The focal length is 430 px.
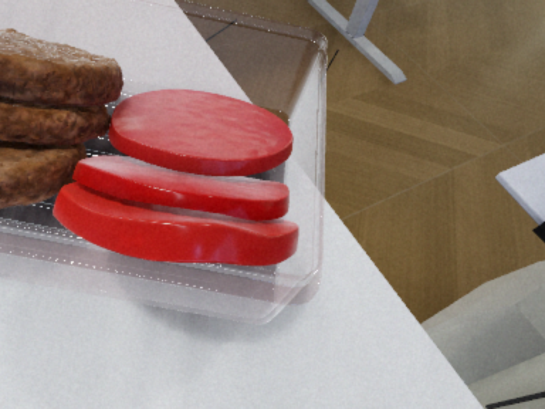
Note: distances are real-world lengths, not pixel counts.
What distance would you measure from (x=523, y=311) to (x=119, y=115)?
2.433 feet

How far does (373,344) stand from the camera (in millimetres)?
179

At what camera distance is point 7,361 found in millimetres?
145

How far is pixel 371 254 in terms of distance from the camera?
1.214 meters

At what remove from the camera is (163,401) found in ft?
0.490

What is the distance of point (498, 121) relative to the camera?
1683 mm

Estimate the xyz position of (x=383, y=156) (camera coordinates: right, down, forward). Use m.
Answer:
(0.367, -0.158, 1.445)

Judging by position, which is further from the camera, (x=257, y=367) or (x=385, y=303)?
(x=385, y=303)

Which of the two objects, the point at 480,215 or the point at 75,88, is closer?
the point at 75,88

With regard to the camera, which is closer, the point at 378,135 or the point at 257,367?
the point at 257,367

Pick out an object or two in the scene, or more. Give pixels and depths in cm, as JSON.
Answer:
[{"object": "tomato slice", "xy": [232, 139], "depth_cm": 18.1}]

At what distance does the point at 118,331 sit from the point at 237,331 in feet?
0.151

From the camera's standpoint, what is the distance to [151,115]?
7.41 inches

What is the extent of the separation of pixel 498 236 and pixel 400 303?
1322 mm

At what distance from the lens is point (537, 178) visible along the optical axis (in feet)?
1.037

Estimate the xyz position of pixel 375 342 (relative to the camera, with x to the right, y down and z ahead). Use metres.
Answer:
(0.042, 0.057, 0.180)

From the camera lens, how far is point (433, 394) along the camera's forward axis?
17.3 cm

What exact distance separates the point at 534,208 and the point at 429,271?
97.9 cm
